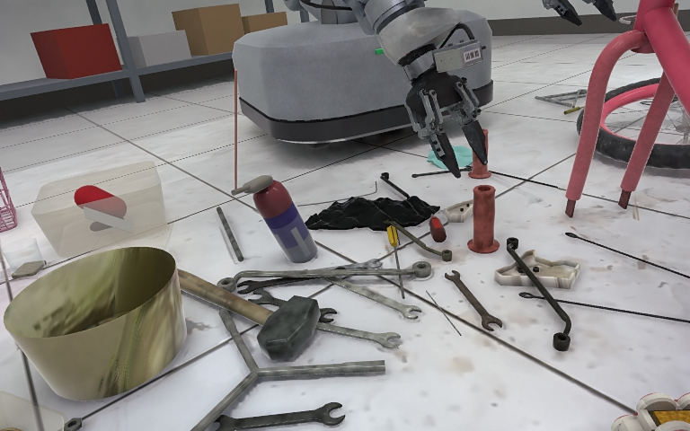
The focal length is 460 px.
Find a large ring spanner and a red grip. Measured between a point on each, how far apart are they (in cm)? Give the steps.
Large ring spanner: pixel (423, 272), depth ~ 57.9 cm
Red grip: pixel (481, 217), depth ~ 60.4 cm
Gap across the image ~ 10.5 cm
Depth gap = 60.4 - 57.9 = 2.5 cm
Distance = sqrt(gap across the image**2 + depth gap**2) = sqrt(10.5**2 + 2.5**2) = 10.8 cm
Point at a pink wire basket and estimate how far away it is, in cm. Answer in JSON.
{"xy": [14, 216], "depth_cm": 92.9}
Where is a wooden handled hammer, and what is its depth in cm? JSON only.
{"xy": [279, 340], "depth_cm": 46.4}
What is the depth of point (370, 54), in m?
0.936
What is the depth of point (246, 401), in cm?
43.2
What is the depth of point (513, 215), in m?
0.709
